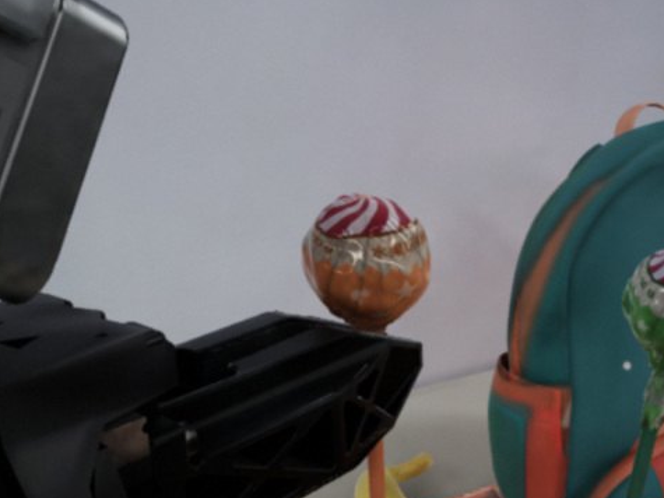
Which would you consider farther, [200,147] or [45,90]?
[200,147]

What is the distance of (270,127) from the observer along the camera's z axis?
0.732 metres

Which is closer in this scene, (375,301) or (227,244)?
(375,301)

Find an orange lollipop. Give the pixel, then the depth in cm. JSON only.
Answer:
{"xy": [389, 263], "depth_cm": 18.4}

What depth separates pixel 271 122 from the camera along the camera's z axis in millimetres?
732

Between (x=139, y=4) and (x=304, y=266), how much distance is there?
1.697 ft

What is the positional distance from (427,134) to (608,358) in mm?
314

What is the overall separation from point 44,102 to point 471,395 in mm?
750

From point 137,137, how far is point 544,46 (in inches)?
14.57

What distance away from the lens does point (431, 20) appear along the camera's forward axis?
773 millimetres

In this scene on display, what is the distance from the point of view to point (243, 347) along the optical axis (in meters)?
0.182

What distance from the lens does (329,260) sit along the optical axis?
0.609ft

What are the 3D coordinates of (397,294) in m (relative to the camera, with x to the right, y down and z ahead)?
(0.013, 0.009, 0.186)

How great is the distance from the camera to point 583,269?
0.541 meters

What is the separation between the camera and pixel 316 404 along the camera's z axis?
165 mm

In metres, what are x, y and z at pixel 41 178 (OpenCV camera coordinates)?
(-0.037, -0.009, 0.119)

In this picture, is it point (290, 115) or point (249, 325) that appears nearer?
point (249, 325)

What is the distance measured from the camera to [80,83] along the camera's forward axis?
122 mm
